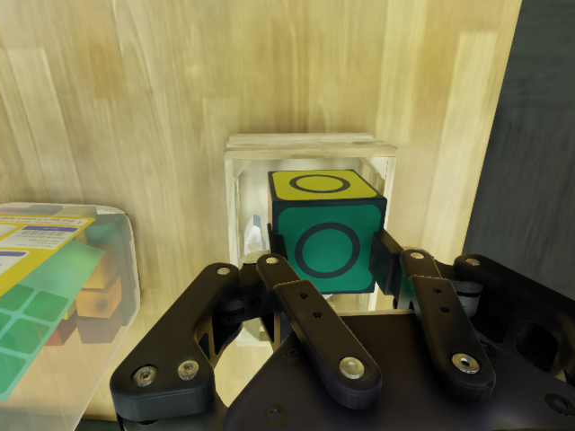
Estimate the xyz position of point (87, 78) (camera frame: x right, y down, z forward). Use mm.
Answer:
(-148, -101, 223)

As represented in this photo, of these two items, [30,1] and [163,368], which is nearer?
[163,368]

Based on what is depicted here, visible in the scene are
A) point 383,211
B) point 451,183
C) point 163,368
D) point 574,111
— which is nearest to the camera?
point 163,368

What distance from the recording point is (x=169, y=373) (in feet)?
0.24

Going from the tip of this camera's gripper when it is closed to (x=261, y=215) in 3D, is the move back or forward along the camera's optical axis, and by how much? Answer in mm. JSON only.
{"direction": "forward", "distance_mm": 100}

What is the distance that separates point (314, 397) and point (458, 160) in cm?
25.8

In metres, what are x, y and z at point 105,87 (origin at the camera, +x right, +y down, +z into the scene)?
(-0.136, -0.095, 0.226)

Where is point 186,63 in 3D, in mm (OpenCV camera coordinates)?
(-74, -111, 226)

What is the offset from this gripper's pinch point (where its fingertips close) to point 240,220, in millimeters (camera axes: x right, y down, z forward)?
(-58, -7, 94)

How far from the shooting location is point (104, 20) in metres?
0.21

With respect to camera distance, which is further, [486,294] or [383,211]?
[383,211]

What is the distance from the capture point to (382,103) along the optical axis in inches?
9.84

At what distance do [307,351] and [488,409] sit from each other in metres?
0.04

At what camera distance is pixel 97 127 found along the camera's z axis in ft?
0.77

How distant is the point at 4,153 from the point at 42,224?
0.267ft

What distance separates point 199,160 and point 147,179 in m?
0.05

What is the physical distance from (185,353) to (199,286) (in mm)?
29

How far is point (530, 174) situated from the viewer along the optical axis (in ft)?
3.54

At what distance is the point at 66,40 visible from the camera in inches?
8.38

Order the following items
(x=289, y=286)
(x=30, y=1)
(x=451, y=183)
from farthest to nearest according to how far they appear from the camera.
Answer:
(x=451, y=183), (x=30, y=1), (x=289, y=286)

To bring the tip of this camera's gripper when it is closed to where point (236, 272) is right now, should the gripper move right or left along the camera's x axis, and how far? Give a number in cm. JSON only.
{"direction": "left", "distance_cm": 3.6}

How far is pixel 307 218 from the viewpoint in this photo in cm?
14.9

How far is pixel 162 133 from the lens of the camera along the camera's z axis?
0.795 ft

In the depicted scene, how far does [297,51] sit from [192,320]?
0.21 meters

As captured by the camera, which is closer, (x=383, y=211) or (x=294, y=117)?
(x=383, y=211)

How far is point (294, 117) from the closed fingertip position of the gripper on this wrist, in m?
0.12

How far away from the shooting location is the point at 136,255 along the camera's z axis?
280 millimetres
